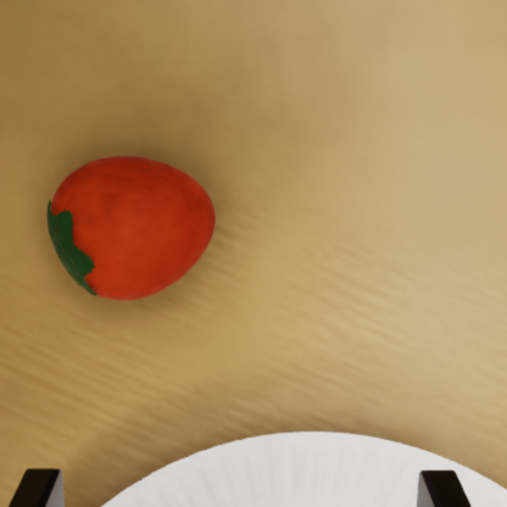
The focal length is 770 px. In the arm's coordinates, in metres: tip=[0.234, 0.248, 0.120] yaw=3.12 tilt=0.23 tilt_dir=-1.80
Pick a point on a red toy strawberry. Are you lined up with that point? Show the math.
Red toy strawberry: pixel (157, 223)
Spot straight below the gripper: (229, 365)
Error right in the image ≈ -0.022 m
Error up in the image ≈ 0.052 m
Image right, in the arm's axes = (cos(yaw), sin(yaw)) = (cos(3.12), sin(3.12)) = (-1.000, 0.022)
Image up, in the arm's axes = (-sin(yaw), cos(yaw)) = (-0.022, -1.000)
Move = error right × image right + error up × image up = -0.022 × (-1.000, 0.022) + 0.052 × (-0.022, -1.000) = (0.021, -0.052) m
Goal = tip + move = (0.234, 0.248) + (0.021, -0.052) = (0.255, 0.196) m
Length of the move = √(0.021² + (-0.052)²) = 0.056 m
Lined up (within 0.02 m)? 0.056 ≥ 0.02, so no
